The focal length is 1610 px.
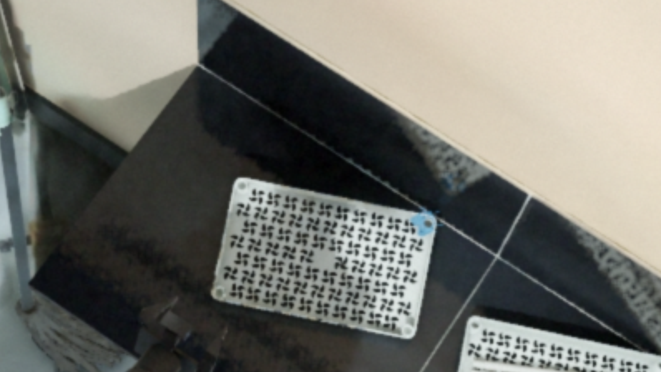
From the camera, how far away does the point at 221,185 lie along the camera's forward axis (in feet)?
8.731

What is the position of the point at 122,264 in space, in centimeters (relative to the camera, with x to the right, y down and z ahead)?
(-33.7, 12.8, 260.2)

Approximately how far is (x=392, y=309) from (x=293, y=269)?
0.174 metres

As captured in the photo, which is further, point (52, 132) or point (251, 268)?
point (52, 132)

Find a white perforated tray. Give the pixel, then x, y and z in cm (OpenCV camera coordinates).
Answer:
(402, 327), at (11.5, 22.6, 255.8)

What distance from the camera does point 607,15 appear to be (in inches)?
73.05

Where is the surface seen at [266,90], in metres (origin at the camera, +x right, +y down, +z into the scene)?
(-0.105, -0.157, 2.649)

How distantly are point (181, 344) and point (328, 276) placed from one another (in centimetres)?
25.8

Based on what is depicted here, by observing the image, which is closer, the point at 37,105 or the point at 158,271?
the point at 158,271

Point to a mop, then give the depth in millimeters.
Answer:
(37,314), 3302 millimeters

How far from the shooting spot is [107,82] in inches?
123.24

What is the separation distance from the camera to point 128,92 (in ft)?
10.179

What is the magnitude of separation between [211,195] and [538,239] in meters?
0.548

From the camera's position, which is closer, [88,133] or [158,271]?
[158,271]

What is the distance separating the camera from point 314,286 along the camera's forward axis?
2612 mm

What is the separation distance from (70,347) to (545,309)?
117.3 cm

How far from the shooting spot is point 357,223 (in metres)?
2.610

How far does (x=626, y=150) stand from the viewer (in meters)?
2.098

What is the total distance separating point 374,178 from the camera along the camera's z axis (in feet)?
8.803
